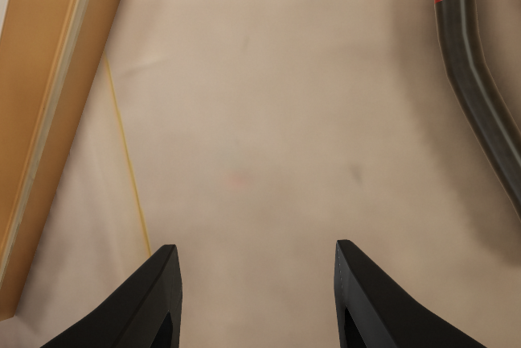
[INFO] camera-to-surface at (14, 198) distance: 268 millimetres
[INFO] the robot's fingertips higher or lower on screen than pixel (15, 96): lower
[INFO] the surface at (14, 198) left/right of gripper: left
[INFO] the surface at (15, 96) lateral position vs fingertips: left 115 millimetres
